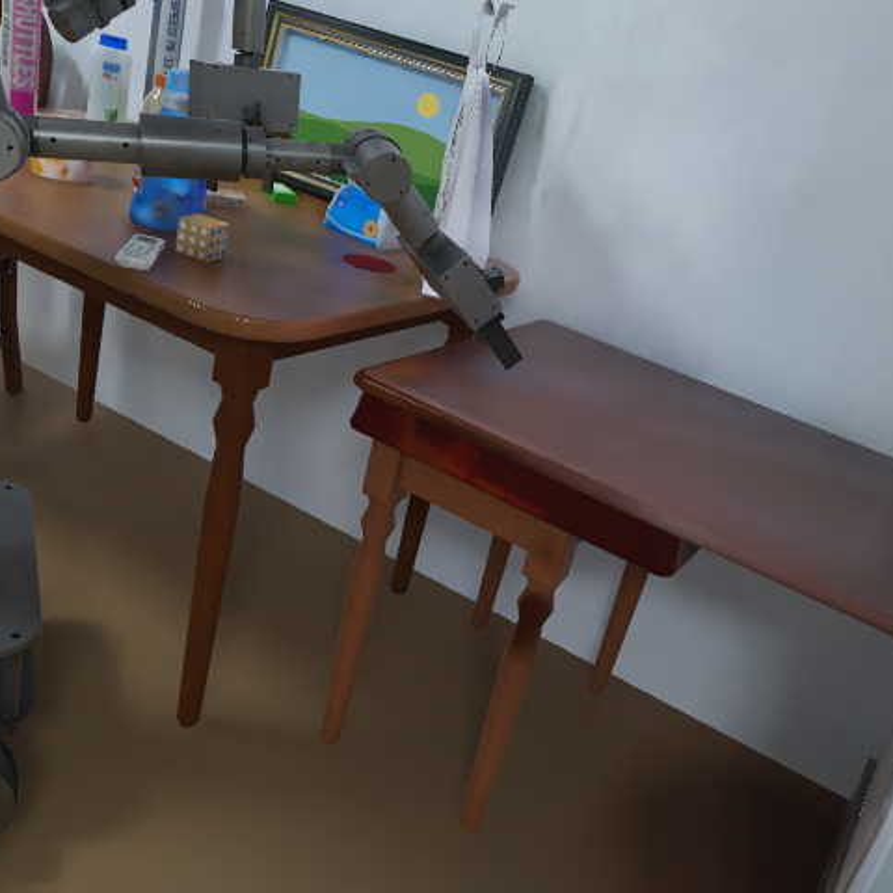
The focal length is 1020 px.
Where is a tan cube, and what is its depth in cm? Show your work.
Position in the image: (196, 242)
Endpoints: (176, 233), (226, 242)
Span in the image = sqrt((226 - 176)^2 + (242 - 233)^2) = 51 px
Physical span ≈ 7.3 cm
Depth = focal length * physical span / span in the image = 1020 * 7.3 / 51 = 146.0 cm
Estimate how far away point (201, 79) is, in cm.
138.1
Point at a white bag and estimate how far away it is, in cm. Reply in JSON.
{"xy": [469, 213], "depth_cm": 164.8}
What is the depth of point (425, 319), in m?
1.874
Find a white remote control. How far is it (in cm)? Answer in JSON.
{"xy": [147, 252], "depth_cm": 146.5}
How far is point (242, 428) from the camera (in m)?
1.498
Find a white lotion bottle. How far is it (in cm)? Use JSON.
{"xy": [105, 77], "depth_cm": 209.6}
